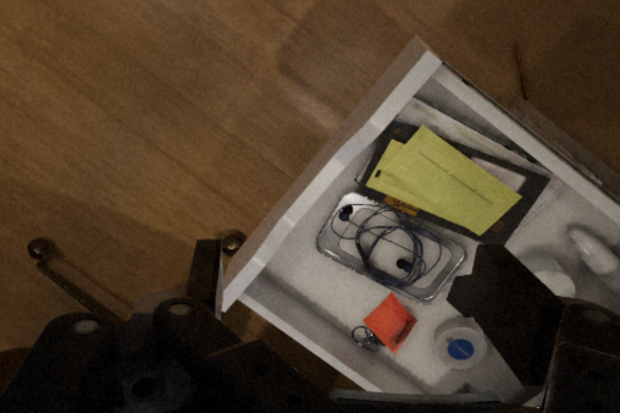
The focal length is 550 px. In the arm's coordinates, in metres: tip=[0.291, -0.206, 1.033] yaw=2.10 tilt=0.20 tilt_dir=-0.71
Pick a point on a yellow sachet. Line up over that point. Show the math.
Yellow sachet: pixel (377, 181)
Going straight down, the gripper lands at: (355, 8)
Error right in the picture ≈ 0.038 m
Error up in the picture ≈ -0.124 m
Picture right, in the arm's axes = (cos(yaw), sin(yaw)) = (cos(2.10), sin(2.10)) = (-0.505, 0.863)
Picture up, in the arm's axes = (-sin(yaw), cos(yaw)) = (-0.863, -0.505)
Move = error right × picture right + error up × picture up = 0.038 × (-0.505, 0.863) + (-0.124) × (-0.863, -0.505) = (0.088, 0.095) m
Target = tip + move = (0.291, -0.206) + (0.088, 0.095) = (0.379, -0.111) m
Distance to move = √(0.088² + 0.095²) = 0.129 m
Lined up already (within 0.02 m)? 0.129 ≥ 0.02, so no
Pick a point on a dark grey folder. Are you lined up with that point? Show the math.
Dark grey folder: pixel (396, 131)
Going straight down, the gripper lands at: (355, 8)
Error right in the picture ≈ 0.049 m
Error up in the picture ≈ -0.070 m
Picture right, in the arm's axes = (cos(yaw), sin(yaw)) = (cos(2.10), sin(2.10)) = (-0.505, 0.863)
Picture up, in the arm's axes = (-sin(yaw), cos(yaw)) = (-0.863, -0.505)
Move = error right × picture right + error up × picture up = 0.049 × (-0.505, 0.863) + (-0.070) × (-0.863, -0.505) = (0.036, 0.078) m
Target = tip + move = (0.291, -0.206) + (0.036, 0.078) = (0.327, -0.128) m
Distance to move = √(0.036² + 0.078²) = 0.086 m
Lined up (within 0.02 m)? 0.086 ≥ 0.02, so no
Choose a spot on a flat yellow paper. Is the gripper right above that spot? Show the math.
Flat yellow paper: pixel (419, 158)
Going straight down, the gripper lands at: (355, 8)
Error right in the picture ≈ 0.074 m
Error up in the picture ≈ -0.093 m
Picture right, in the arm's axes = (cos(yaw), sin(yaw)) = (cos(2.10), sin(2.10)) = (-0.505, 0.863)
Picture up, in the arm's axes = (-sin(yaw), cos(yaw)) = (-0.863, -0.505)
Move = error right × picture right + error up × picture up = 0.074 × (-0.505, 0.863) + (-0.093) × (-0.863, -0.505) = (0.043, 0.111) m
Target = tip + move = (0.291, -0.206) + (0.043, 0.111) = (0.334, -0.095) m
Distance to move = √(0.043² + 0.111²) = 0.119 m
Lined up (within 0.02 m)? 0.119 ≥ 0.02, so no
